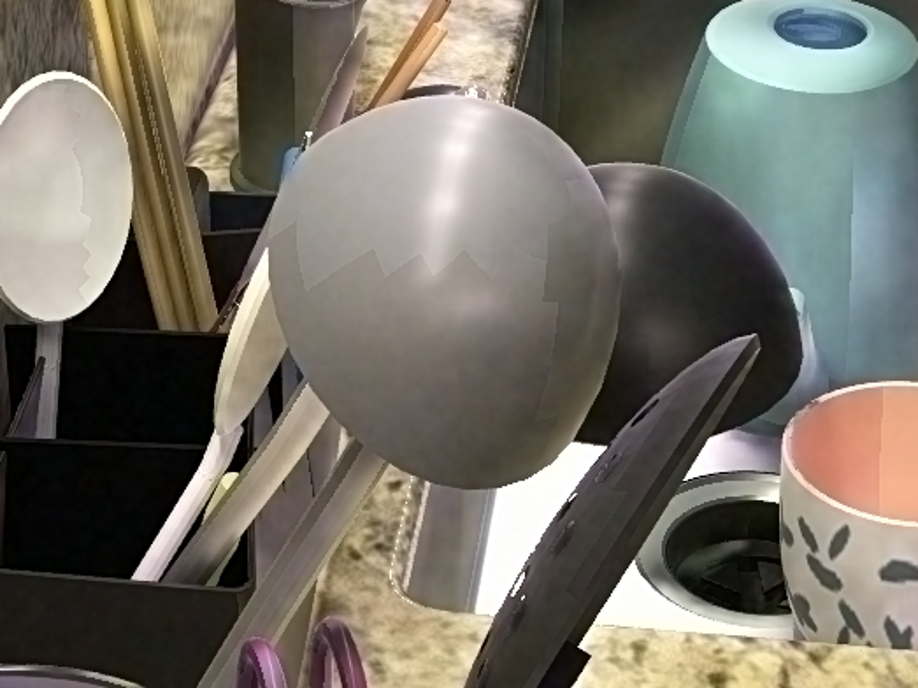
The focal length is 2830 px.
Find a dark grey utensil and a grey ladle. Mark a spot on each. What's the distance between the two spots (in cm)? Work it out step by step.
Dark grey utensil: pixel (548, 643), depth ~ 43.2 cm
Grey ladle: pixel (460, 290), depth ~ 53.0 cm
Offset across the image ~ 5.6 cm
Depth offset = 53.0 - 43.2 = 9.8 cm
Straight-line distance = sqrt(offset across the image**2 + depth offset**2) = sqrt(5.6**2 + 9.8**2) = 11.3 cm
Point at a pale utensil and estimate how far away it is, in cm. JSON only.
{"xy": [267, 346], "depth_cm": 74.2}
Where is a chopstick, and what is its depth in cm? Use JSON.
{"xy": [179, 297], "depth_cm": 82.4}
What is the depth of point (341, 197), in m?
0.542
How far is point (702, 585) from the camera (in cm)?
119.1
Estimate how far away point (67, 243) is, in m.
0.773
